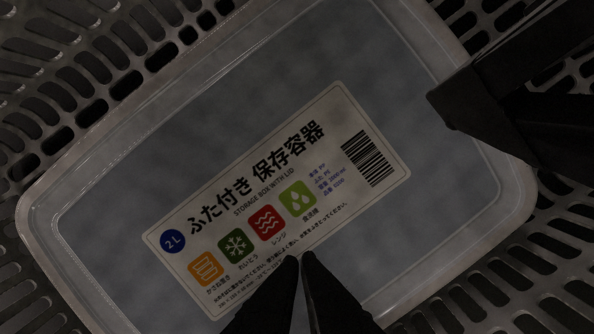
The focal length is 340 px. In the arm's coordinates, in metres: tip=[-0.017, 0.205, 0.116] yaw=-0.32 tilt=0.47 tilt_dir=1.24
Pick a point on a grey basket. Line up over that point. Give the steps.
Grey basket: at (13, 99)
Spot straight below the gripper: (298, 226)
Error right in the picture ≈ -0.166 m
Error up in the picture ≈ 0.060 m
Picture right, in the arm's axes = (cos(yaw), sin(yaw)) = (cos(-0.32), sin(-0.32)) = (0.949, -0.315)
Picture up, in the arm's axes = (-sin(yaw), cos(yaw)) = (0.315, 0.949)
Move = error right * picture right + error up * picture up = -0.166 * (0.949, -0.315) + 0.060 * (0.315, 0.949) = (-0.139, 0.109) m
Target = tip + move = (-0.017, 0.205) + (-0.139, 0.109) = (-0.156, 0.314) m
Length of the move = sqrt((-0.139)^2 + 0.109^2) = 0.177 m
Already lined up (within 0.02 m)? 0.177 >= 0.02, so no
